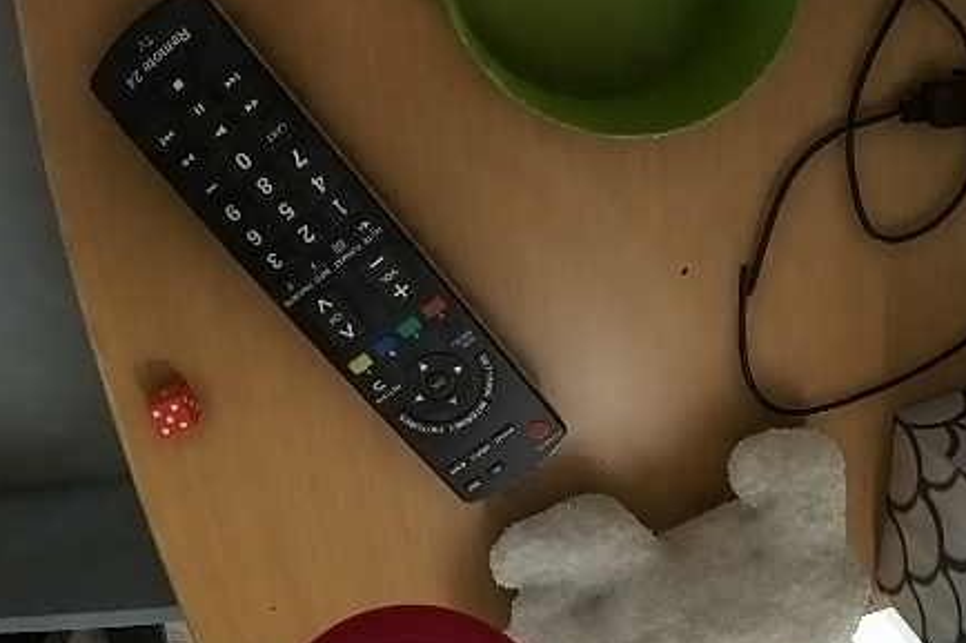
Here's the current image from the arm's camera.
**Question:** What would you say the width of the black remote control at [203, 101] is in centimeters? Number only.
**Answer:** 4.9

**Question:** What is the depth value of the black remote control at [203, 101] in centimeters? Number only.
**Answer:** 24.4

